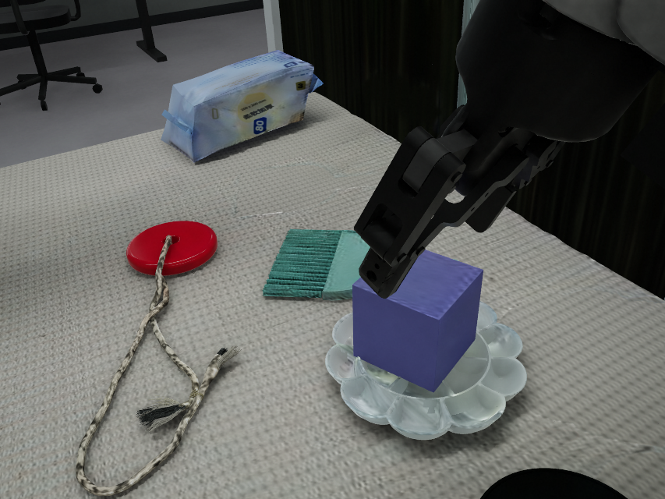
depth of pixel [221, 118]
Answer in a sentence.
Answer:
From the lens, pixel [221, 118] is about 88.4 centimeters away.
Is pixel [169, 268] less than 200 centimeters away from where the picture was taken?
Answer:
yep
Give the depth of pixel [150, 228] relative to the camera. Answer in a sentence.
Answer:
Pixel [150, 228] is at a depth of 69.3 centimeters.
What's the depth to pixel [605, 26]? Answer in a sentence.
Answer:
Relative to the camera, pixel [605, 26] sits at a depth of 20.5 centimeters.
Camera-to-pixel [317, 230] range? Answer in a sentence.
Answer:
Along the camera's viewing axis, pixel [317, 230] is 68.3 centimeters out.
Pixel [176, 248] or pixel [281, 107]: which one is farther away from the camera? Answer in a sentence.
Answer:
From the camera's viewpoint, the farther of pixel [176, 248] and pixel [281, 107] is pixel [281, 107].
